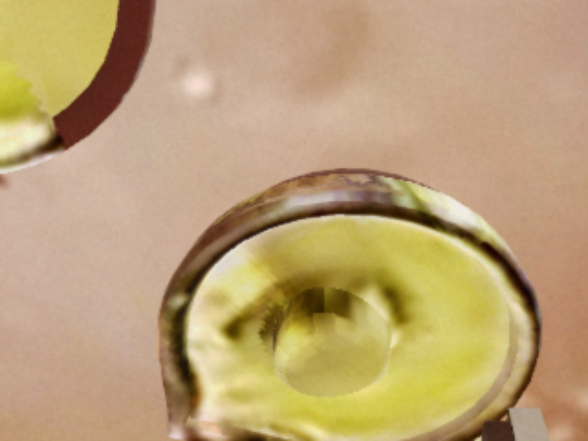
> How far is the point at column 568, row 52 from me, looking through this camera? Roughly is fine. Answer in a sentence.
The point at column 568, row 52 sits about 21 cm away.
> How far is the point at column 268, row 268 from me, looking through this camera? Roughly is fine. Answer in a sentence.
The point at column 268, row 268 sits about 21 cm away.
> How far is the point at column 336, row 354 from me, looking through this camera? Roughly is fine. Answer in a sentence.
The point at column 336, row 354 sits about 21 cm away.
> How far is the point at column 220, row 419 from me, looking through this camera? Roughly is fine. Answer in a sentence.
The point at column 220, row 419 sits about 24 cm away.
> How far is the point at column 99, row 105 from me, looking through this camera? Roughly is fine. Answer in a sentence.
The point at column 99, row 105 sits about 19 cm away.
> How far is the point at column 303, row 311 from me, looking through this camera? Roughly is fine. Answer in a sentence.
The point at column 303, row 311 sits about 21 cm away.
